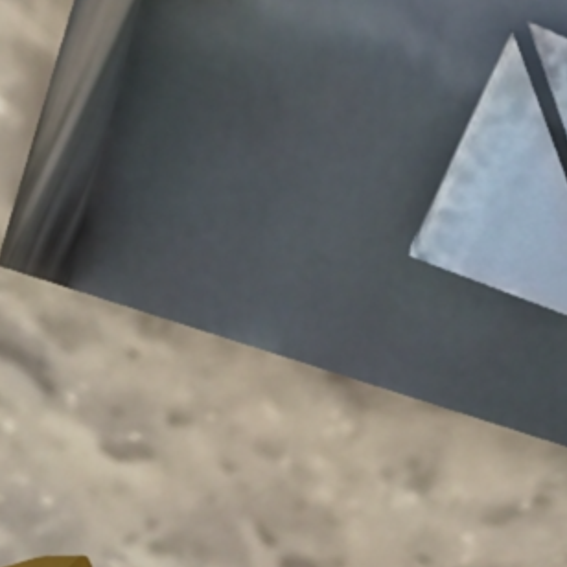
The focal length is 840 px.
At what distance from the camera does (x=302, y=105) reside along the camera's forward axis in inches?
4.12

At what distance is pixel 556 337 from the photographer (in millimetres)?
117

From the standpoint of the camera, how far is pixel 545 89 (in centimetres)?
9.9

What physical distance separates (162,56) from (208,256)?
28mm

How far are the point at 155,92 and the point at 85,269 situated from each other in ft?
0.10

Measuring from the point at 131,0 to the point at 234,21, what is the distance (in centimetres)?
1.2

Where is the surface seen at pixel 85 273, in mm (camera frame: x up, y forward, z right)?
(2, 122, -28)

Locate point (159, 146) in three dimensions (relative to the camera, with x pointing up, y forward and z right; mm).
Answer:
(18, 110, -16)

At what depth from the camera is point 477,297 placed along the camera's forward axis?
0.12m

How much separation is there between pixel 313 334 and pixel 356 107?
35 millimetres

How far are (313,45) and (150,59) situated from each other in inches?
0.82

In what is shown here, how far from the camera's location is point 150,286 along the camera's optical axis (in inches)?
4.78

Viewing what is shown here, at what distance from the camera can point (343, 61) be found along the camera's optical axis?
10.1 cm

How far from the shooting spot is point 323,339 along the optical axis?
122 mm

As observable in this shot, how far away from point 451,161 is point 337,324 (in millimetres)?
30

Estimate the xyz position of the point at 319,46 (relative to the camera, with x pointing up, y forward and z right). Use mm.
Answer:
(29, 101, 4)

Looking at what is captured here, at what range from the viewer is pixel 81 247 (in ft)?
0.39

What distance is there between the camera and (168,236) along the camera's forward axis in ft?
0.38
